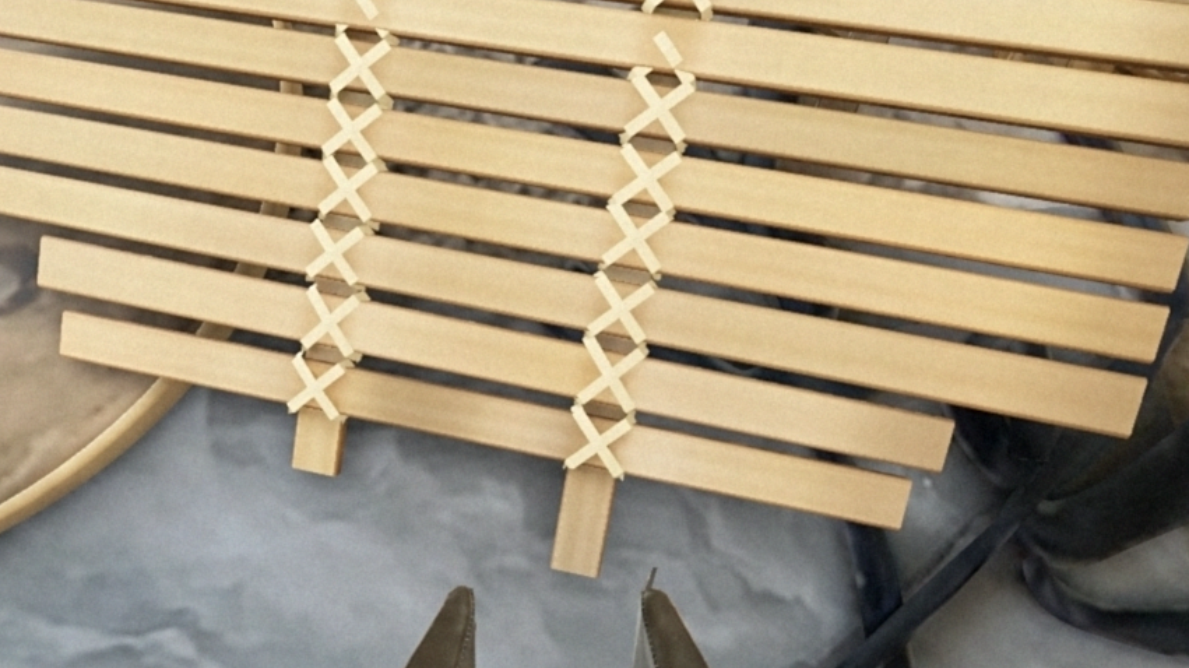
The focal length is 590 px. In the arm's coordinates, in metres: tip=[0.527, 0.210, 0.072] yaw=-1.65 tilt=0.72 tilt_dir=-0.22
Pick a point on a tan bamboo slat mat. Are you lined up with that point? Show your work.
Tan bamboo slat mat: pixel (648, 122)
Spot straight below the gripper: (519, 536)
Error right in the image ≈ 0.021 m
Error up in the image ≈ 0.109 m
Image right, in the arm's axes = (cos(yaw), sin(yaw)) = (cos(-1.65), sin(-1.65)) = (-0.079, -0.997)
Image up, in the arm's axes = (-sin(yaw), cos(yaw)) = (0.997, -0.079)
Move = error right × image right + error up × image up = 0.021 × (-0.079, -0.997) + 0.109 × (0.997, -0.079) = (0.107, -0.030) m
New position = tip + move = (0.527, 0.210) + (0.107, -0.030) = (0.634, 0.180) m
Distance to move = √(0.107² + (-0.030)²) = 0.111 m
Lined up (within 0.02 m)? 0.111 ≥ 0.02, so no
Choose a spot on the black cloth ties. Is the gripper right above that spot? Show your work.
Black cloth ties: pixel (1154, 505)
Spot straight below the gripper: (519, 536)
Error right in the image ≈ 0.219 m
Error up in the image ≈ 0.021 m
Image right, in the arm's axes = (cos(yaw), sin(yaw)) = (cos(-1.65), sin(-1.65)) = (-0.079, -0.997)
Image up, in the arm's axes = (-sin(yaw), cos(yaw)) = (0.997, -0.079)
Move = error right × image right + error up × image up = 0.219 × (-0.079, -0.997) + 0.021 × (0.997, -0.079) = (0.004, -0.220) m
New position = tip + move = (0.527, 0.210) + (0.004, -0.220) = (0.531, -0.010) m
Distance to move = √(0.004² + (-0.220)²) = 0.220 m
Lined up (within 0.02 m)? 0.220 ≥ 0.02, so no
